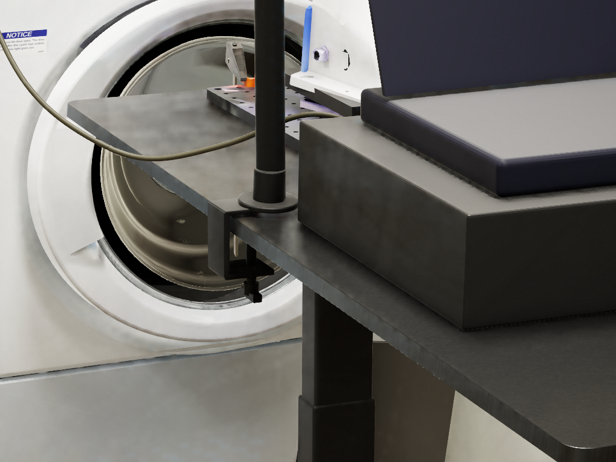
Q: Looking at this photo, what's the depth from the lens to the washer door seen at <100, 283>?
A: 3.09 m
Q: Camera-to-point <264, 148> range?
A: 2.24 m
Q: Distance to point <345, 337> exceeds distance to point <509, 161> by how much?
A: 0.87 m
